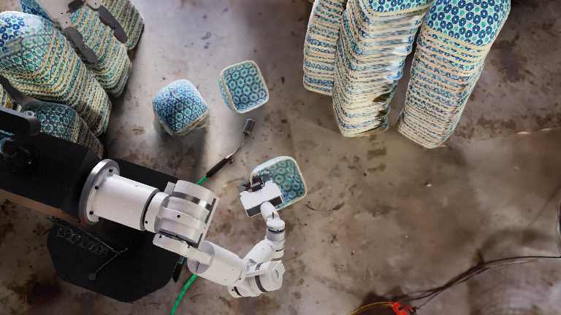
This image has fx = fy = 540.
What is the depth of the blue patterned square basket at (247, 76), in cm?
252.0
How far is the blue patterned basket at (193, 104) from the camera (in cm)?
243.6
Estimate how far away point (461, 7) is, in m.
1.567
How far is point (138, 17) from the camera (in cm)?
260.7
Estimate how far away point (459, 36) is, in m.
1.616
